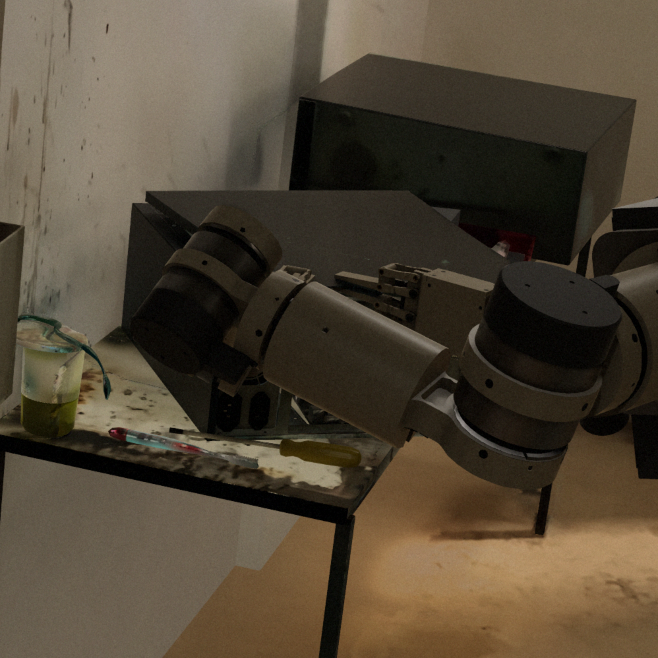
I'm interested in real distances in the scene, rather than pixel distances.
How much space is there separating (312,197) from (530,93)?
994mm

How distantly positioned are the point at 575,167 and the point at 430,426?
5.208ft

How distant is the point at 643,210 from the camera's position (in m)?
2.077

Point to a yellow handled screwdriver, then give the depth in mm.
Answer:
(321,451), 2518 mm

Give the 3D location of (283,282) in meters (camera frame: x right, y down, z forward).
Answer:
(-0.040, -0.041, 1.916)

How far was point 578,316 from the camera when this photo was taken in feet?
5.858

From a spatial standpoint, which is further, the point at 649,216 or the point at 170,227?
the point at 170,227

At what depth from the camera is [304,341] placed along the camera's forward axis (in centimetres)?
188.3

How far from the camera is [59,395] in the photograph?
8.180 feet

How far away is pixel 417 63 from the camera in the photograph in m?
3.881

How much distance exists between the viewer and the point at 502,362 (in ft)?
5.904

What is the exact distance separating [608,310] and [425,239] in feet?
3.090

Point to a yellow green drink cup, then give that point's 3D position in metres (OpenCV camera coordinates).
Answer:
(45, 411), at (-0.323, 0.093, 2.497)

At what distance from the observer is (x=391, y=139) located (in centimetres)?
346.7

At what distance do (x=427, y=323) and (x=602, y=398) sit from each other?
597 millimetres

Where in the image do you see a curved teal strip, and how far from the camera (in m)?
[85,348], 2.466 m

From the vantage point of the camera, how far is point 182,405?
263.8 cm

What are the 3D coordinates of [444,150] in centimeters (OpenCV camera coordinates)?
(18.2, -28.0, 344.7)

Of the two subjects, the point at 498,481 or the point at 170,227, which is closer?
the point at 498,481

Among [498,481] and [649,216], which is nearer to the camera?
[498,481]
